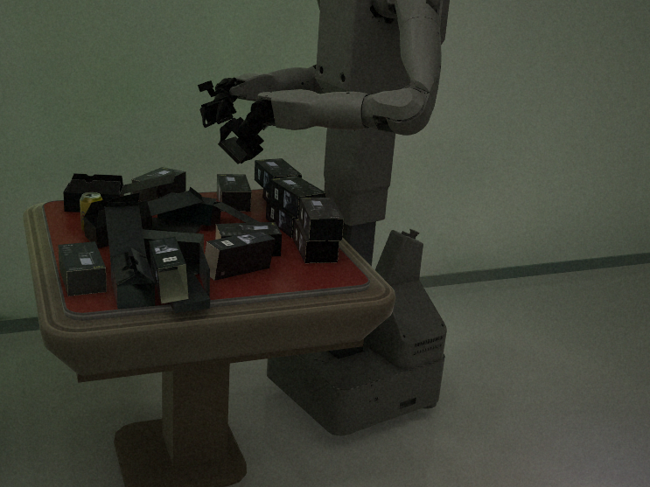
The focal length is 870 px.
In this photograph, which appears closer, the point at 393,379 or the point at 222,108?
the point at 222,108

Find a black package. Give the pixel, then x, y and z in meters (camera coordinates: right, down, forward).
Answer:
[229, 186], at (-0.315, -0.188, 2.887)

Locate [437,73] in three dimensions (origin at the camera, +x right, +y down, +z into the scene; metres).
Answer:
(0.307, -0.462, 2.376)

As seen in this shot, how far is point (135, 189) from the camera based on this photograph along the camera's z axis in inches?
109.18

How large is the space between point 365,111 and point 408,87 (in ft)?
0.435

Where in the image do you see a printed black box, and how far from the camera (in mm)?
(221, 260), 2349 mm

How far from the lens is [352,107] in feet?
7.764

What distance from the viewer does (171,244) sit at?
7.492 feet

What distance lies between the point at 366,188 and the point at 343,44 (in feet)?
1.591

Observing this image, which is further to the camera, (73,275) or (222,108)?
(222,108)

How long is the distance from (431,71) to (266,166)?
0.745 m

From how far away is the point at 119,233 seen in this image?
2.365 m

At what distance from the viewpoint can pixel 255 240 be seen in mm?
2400

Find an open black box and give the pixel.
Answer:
(130, 246)

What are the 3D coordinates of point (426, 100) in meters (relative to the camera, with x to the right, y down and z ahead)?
(0.270, -0.379, 2.318)

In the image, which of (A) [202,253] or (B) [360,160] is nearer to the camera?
(A) [202,253]

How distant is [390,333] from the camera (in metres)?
3.109

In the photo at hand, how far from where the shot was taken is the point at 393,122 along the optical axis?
2.322 meters

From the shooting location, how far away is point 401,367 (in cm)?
309.9

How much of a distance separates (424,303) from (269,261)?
92.2cm
